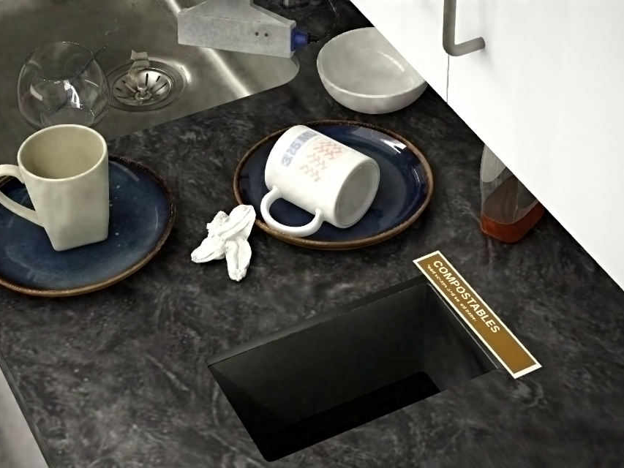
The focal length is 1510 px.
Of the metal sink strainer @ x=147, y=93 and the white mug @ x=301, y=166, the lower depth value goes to the white mug.
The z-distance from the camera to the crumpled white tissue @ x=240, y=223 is 1.6 m.
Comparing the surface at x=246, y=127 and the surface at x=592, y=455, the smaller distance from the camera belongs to the surface at x=592, y=455.
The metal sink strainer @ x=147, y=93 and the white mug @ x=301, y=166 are 0.6 m apart.
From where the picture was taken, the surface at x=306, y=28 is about 1.9 m away.
